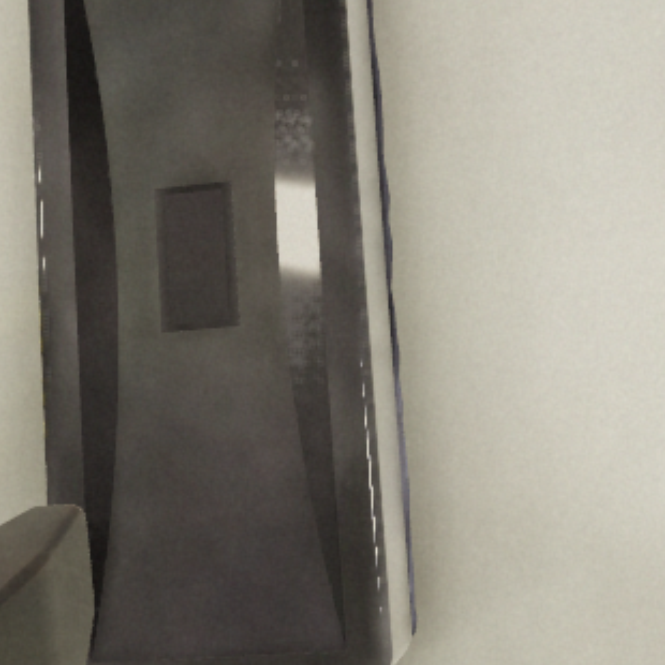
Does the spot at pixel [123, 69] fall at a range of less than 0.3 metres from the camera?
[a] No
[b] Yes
[b] Yes

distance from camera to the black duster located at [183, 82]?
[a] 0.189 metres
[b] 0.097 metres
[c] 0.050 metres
[a] 0.189 metres

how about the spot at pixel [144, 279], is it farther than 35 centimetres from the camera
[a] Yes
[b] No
[b] No

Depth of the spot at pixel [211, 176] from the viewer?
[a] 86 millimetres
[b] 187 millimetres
[b] 187 millimetres

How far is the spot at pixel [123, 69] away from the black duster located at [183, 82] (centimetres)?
0.9 centimetres

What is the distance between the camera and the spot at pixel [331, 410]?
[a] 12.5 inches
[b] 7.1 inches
[b] 7.1 inches

